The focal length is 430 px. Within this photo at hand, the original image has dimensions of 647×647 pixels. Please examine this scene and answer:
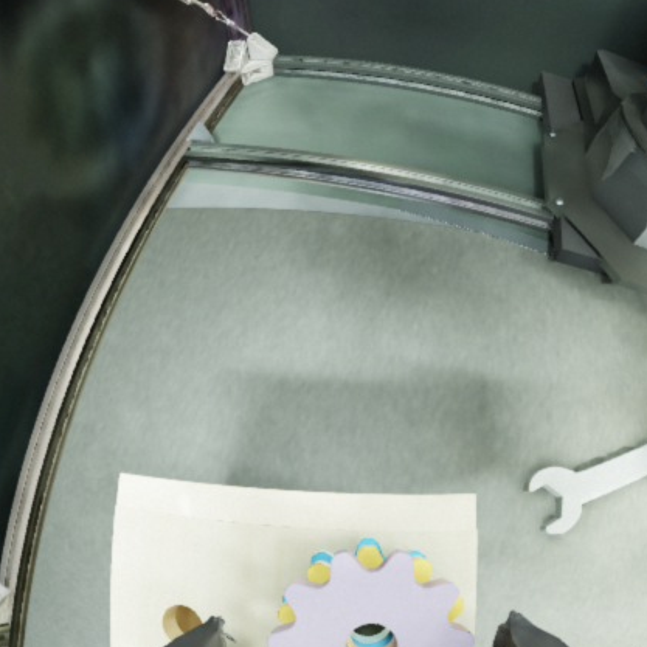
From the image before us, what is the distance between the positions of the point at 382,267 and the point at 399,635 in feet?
0.853

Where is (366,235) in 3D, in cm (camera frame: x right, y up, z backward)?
(3.3, 6.9, -33.0)

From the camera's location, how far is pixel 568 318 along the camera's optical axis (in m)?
0.288

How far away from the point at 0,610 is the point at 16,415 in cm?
14.4

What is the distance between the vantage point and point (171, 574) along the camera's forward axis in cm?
12.1

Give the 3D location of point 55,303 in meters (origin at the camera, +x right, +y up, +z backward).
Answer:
(-0.200, 0.018, -0.278)

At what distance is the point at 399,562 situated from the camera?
0.314 feet

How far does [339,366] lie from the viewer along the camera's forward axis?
285mm

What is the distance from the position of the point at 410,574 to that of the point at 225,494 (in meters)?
0.067

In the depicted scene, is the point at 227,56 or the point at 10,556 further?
the point at 227,56

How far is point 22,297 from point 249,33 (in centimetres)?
36.6

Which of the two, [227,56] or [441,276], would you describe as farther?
[227,56]

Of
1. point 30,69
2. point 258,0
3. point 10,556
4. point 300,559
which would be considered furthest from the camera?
point 258,0

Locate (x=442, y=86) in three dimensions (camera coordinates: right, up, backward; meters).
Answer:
(0.121, 0.256, -0.399)

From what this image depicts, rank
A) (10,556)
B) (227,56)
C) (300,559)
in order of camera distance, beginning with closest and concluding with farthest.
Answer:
1. (300,559)
2. (10,556)
3. (227,56)

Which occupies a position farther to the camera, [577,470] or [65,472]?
[65,472]

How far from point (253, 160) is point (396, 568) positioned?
1.105 feet

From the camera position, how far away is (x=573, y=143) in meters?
0.323

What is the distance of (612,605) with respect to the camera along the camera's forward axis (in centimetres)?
19.5

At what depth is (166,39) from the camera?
1.031ft

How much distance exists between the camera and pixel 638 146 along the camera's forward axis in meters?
0.229

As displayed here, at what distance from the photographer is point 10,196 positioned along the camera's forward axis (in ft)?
0.702

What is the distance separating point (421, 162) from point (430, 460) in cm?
26.0
